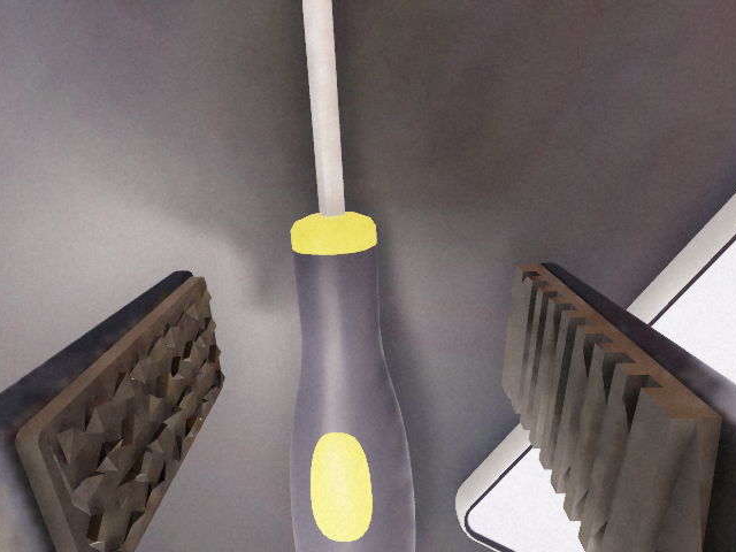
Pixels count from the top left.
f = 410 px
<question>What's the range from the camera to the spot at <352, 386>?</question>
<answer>7.6 centimeters</answer>
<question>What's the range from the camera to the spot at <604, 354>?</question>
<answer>4.3 centimeters</answer>
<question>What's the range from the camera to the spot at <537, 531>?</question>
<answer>10.7 centimeters</answer>
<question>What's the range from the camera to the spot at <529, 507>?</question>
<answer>10.4 centimeters</answer>
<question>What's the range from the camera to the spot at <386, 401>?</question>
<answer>8.1 centimeters</answer>
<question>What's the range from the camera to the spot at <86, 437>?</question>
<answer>3.9 centimeters</answer>
